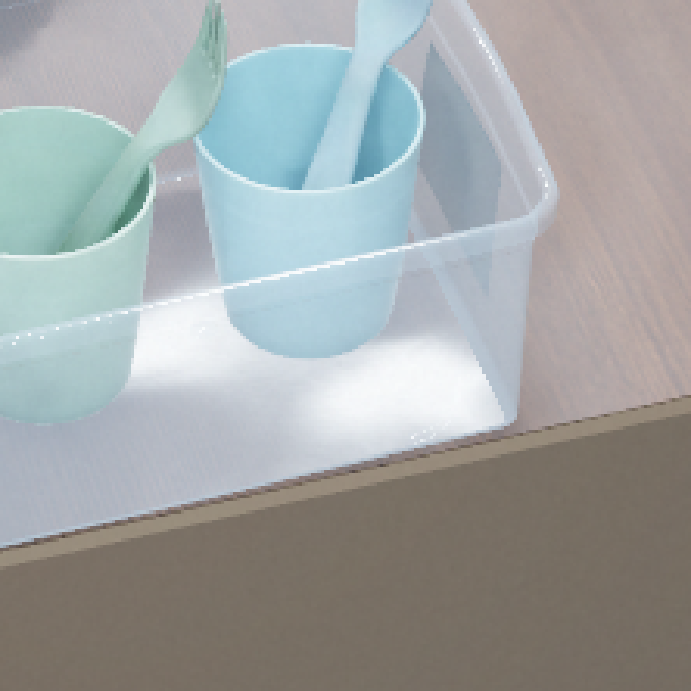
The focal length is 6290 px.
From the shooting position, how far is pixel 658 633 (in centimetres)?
108.3

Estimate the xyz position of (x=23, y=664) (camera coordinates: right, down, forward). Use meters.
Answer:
(-0.053, 0.053, 1.036)

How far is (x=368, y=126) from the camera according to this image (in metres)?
2.074

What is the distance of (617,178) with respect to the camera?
7.053 feet

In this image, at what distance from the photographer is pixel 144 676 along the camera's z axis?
1.048m

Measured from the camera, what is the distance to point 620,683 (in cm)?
108.8

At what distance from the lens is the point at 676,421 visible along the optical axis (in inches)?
41.37

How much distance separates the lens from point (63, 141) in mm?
2047

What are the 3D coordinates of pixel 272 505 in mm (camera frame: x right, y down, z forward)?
(-12, 26, 1032)

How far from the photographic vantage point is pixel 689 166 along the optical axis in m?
2.154
